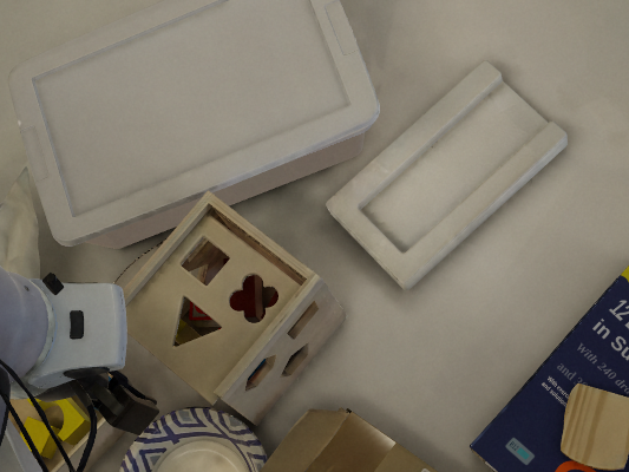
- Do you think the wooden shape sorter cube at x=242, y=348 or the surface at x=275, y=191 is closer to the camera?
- The wooden shape sorter cube at x=242, y=348
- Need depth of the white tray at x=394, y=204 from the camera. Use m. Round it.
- 1.3 metres
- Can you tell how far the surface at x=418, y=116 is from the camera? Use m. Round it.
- 1.4 metres
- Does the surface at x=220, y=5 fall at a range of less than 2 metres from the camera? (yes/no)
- Yes
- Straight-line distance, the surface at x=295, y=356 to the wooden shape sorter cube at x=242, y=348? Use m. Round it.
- 0.1 metres
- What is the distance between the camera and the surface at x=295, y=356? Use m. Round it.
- 1.3 metres
